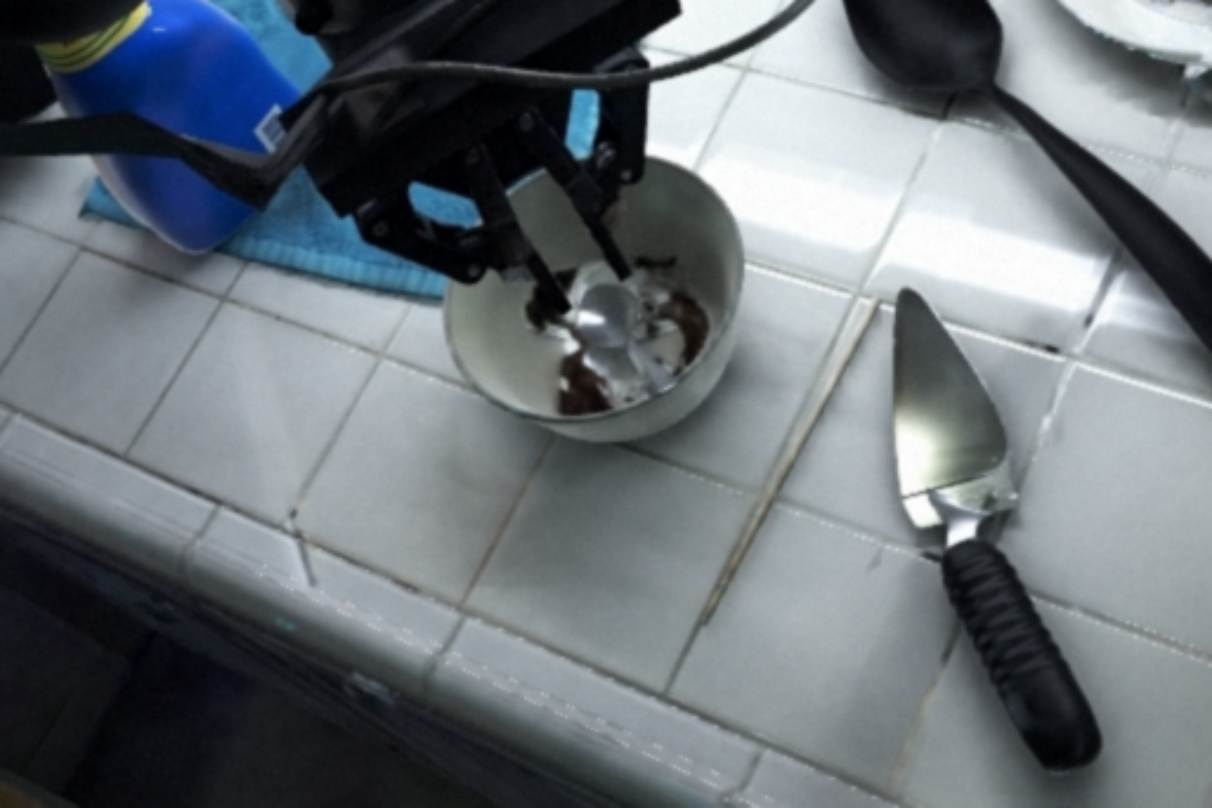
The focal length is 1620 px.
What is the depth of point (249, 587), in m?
0.804
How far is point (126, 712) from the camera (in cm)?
187.5
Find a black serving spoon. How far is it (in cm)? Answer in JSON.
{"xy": [910, 31], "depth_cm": 84.5}
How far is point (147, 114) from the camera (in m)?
0.827
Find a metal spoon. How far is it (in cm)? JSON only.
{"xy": [615, 303], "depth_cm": 80.9}
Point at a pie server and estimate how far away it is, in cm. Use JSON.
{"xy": [934, 424], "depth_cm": 72.4}
